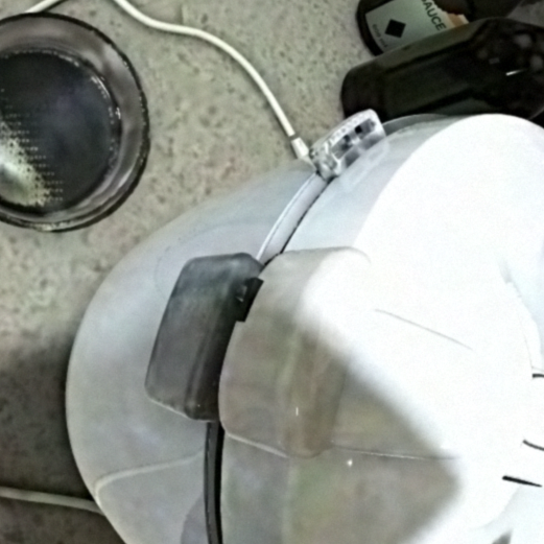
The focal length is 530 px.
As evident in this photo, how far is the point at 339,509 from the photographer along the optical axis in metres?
0.11

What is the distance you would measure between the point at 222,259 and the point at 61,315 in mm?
200

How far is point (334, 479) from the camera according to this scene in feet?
0.38

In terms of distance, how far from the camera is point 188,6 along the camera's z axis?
0.37 meters

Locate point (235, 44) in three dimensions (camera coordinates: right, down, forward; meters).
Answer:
(-0.032, -0.178, 0.393)

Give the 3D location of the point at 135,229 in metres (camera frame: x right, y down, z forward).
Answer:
(-0.090, -0.028, 0.342)

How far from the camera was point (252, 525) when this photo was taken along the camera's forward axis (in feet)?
0.40

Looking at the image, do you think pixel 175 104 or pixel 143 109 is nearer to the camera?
pixel 143 109

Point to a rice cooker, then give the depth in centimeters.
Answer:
[310,393], 11.6 centimeters

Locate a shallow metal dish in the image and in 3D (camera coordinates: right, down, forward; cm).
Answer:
(21,100), at (-15.8, -10.5, 29.6)

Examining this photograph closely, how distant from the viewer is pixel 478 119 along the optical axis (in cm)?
16.6

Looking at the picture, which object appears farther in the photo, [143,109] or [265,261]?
[143,109]

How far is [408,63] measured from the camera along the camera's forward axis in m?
0.39

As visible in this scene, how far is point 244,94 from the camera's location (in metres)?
0.40

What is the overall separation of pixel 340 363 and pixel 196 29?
1.067 feet

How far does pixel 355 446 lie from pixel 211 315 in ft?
0.17

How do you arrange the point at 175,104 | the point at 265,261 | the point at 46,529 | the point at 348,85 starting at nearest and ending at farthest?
the point at 265,261 → the point at 46,529 → the point at 175,104 → the point at 348,85

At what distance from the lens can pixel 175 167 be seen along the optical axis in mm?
361
